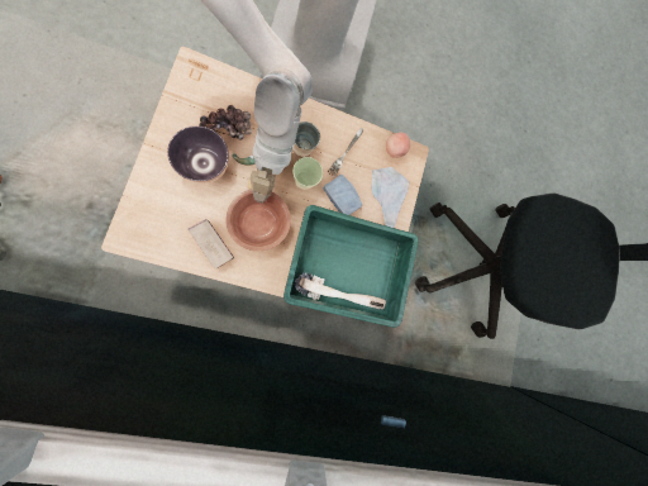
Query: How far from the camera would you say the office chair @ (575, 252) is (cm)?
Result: 96.7 centimetres
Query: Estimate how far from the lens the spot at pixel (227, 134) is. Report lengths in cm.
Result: 78.2 centimetres
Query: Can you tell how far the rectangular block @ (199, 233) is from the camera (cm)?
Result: 71.4 centimetres
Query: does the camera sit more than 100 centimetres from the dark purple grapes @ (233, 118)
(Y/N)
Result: N
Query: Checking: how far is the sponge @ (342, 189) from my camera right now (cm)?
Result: 81.2 centimetres
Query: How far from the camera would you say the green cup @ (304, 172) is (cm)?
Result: 81.6 centimetres
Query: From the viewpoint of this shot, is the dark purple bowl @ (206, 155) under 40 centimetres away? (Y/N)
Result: N
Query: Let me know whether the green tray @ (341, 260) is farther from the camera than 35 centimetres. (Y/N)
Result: Y
